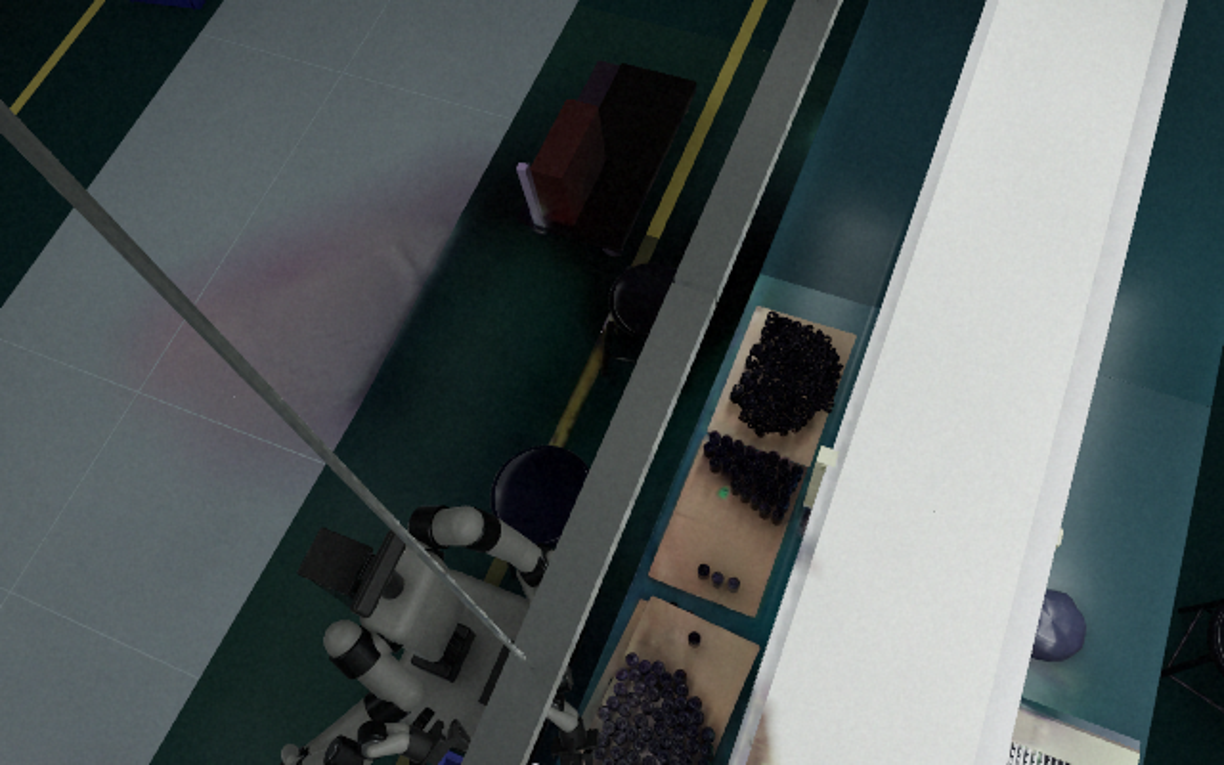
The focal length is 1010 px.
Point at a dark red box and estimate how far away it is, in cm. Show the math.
Pixel: (565, 174)
Endpoints: (543, 213), (596, 107)
Span in pixels = √((596 - 543)² + (213 - 107)²) = 119 px
Real span ≈ 41.7 cm
Distance from the camera = focal length × real span / span in pixels = 1010 × 41.7 / 119 = 353.9 cm
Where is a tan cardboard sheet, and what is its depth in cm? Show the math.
Pixel: (729, 542)
Endpoints: (677, 505), (782, 542)
Span in pixels = √((782 - 677)² + (542 - 505)²) = 111 px
Real span ≈ 28.1 cm
Distance from the camera = focal length × real span / span in pixels = 1010 × 28.1 / 111 = 255.7 cm
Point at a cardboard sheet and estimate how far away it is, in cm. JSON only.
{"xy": [733, 425], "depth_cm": 269.3}
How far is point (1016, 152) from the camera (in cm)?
256.4
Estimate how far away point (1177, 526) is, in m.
2.476
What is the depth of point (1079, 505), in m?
2.520
